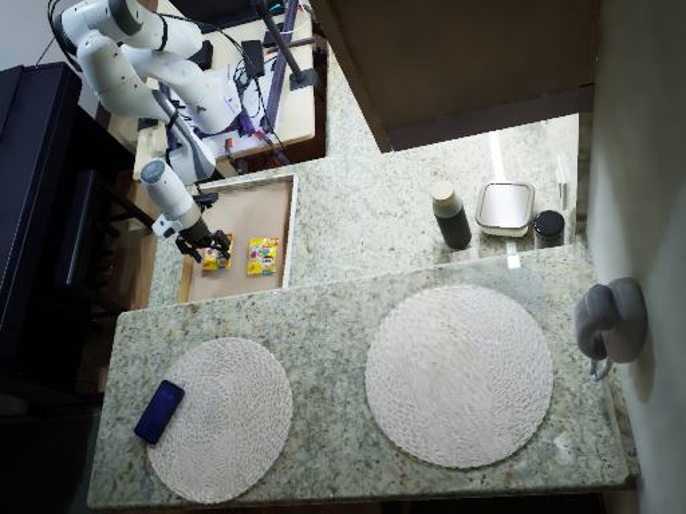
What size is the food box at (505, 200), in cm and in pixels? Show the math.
Real size ~ 13.7 cm
Endpoints: (499, 235), (509, 180)
Apparent size = sqrt((509 - 499)**2 + (235 - 180)**2) = 56 px
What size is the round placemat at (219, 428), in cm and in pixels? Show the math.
Real size ~ 37.4 cm
Endpoints: (202, 503), (241, 338)
Apparent size = sqrt((241 - 202)**2 + (503 - 338)**2) = 170 px
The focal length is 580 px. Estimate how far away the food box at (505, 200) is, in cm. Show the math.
Depth = focal length * real size / apparent size = 580 * 13.7 / 56 = 141.9 cm
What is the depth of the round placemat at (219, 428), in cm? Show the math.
Depth = focal length * real size / apparent size = 580 * 37.4 / 170 = 127.6 cm
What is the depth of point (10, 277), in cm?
215.6
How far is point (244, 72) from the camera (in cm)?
212.7
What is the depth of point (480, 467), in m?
1.123
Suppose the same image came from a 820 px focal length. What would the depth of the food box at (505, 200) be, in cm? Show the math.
Depth = focal length * real size / apparent size = 820 * 13.7 / 56 = 200.6 cm
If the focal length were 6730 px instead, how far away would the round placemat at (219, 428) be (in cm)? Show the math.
Depth = focal length * real size / apparent size = 6730 * 37.4 / 170 = 1480.6 cm
